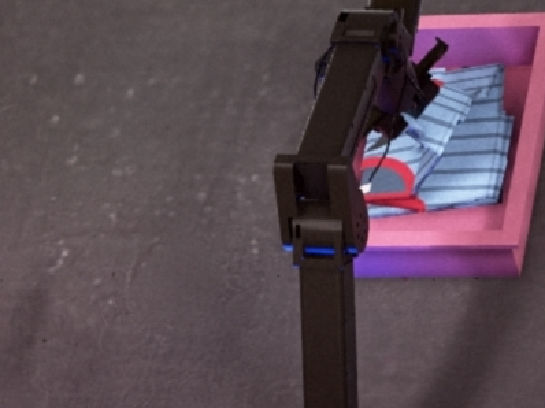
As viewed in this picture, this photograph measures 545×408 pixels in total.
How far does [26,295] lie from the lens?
174.10 inches

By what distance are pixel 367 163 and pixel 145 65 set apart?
1.285 ft

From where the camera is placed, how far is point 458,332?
4217 mm

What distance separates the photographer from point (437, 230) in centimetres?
432.0

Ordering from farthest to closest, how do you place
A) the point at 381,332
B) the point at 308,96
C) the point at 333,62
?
the point at 308,96
the point at 381,332
the point at 333,62

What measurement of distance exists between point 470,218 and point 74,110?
0.59 metres

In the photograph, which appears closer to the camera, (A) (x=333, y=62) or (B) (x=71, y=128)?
(A) (x=333, y=62)

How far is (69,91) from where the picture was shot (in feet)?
15.20

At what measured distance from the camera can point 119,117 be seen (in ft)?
15.03

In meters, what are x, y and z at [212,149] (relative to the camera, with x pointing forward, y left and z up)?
(4.503, 0.075, 0.068)

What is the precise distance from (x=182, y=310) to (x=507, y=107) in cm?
47.9

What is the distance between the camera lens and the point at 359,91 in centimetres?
394.6

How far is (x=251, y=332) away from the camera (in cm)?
429.5

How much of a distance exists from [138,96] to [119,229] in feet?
0.73

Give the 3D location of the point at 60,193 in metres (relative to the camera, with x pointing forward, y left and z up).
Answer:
(4.519, 0.268, 0.013)

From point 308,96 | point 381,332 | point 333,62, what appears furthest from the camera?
point 308,96

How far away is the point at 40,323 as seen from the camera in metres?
4.39

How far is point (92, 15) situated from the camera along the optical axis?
4712 millimetres

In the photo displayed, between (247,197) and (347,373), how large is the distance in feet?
1.80

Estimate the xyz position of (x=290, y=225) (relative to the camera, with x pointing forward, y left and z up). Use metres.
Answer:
(3.915, -0.020, -0.023)

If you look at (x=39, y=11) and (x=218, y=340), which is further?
(x=39, y=11)

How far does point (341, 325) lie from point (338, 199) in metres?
0.15
